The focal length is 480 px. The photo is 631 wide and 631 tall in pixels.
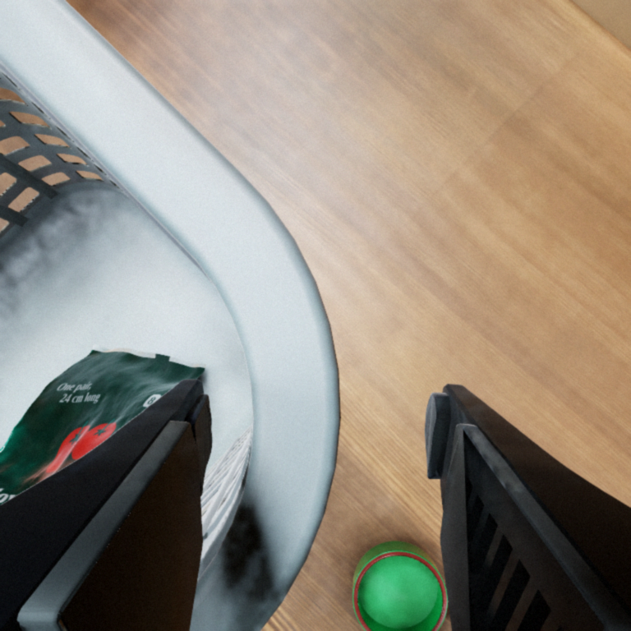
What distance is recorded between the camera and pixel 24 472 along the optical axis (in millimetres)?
249

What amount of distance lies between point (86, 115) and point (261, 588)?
107mm

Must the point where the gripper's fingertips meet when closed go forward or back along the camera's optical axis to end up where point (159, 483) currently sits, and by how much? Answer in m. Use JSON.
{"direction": "back", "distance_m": 0.039}

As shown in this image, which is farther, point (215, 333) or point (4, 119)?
point (215, 333)

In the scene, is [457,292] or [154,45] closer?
[457,292]

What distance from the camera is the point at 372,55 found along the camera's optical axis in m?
0.39

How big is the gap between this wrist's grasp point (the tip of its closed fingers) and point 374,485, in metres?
0.29

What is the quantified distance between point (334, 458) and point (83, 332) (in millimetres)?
323

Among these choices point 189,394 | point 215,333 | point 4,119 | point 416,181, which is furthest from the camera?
point 416,181

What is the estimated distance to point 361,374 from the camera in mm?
377

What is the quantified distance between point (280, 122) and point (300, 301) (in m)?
0.33

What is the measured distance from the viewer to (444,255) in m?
0.38

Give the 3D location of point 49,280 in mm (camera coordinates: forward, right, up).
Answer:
(371, -204, 27)

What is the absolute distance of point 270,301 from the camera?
101mm

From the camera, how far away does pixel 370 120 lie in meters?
0.39

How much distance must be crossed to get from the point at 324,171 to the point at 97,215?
0.18 metres

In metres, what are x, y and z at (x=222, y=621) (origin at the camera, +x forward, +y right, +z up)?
(0.097, -0.019, -0.062)

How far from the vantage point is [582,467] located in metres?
0.36

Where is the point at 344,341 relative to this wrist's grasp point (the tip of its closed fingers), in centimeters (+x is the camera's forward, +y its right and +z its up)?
(27.8, 2.2, -0.2)

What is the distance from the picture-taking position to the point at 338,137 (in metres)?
0.39

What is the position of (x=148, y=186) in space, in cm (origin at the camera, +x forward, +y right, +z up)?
(10.4, -3.6, 2.8)

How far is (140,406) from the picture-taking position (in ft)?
1.10

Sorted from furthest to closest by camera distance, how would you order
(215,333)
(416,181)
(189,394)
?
(416,181) > (215,333) > (189,394)

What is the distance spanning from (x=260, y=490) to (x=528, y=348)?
0.32 m

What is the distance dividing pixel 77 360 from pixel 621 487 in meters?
0.42

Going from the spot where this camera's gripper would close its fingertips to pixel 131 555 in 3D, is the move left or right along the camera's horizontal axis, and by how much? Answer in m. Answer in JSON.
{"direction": "left", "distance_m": 0.021}
